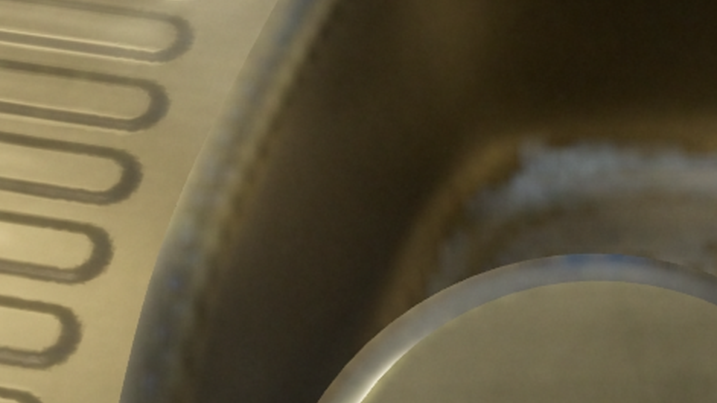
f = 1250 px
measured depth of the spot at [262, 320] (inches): 14.3
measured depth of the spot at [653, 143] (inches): 19.6
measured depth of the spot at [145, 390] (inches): 11.9
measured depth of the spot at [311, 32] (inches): 14.2
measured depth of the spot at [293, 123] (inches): 14.1
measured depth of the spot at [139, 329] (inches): 12.2
